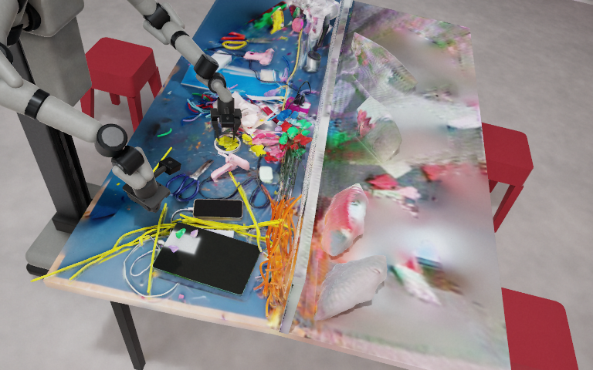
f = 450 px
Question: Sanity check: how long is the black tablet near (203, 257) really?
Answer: Tip to tip, the black tablet near (203, 257) measures about 0.26 m.

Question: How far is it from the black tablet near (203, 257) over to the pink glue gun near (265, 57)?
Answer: The direct distance between the black tablet near (203, 257) and the pink glue gun near (265, 57) works out to 1.02 m.

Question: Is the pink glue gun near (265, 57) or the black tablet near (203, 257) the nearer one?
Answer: Out of the pink glue gun near (265, 57) and the black tablet near (203, 257), closest to the camera is the black tablet.

